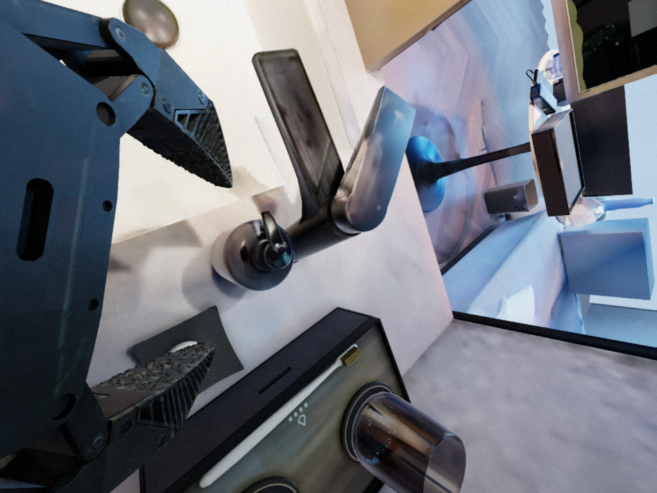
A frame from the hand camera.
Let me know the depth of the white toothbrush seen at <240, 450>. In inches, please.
9.4 in

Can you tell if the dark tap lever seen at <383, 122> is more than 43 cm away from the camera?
no

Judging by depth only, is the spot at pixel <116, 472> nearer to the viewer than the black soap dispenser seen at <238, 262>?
yes

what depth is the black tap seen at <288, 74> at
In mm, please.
222 mm

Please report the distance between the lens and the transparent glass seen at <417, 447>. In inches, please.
9.9 in

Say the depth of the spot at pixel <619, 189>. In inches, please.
43.1 in

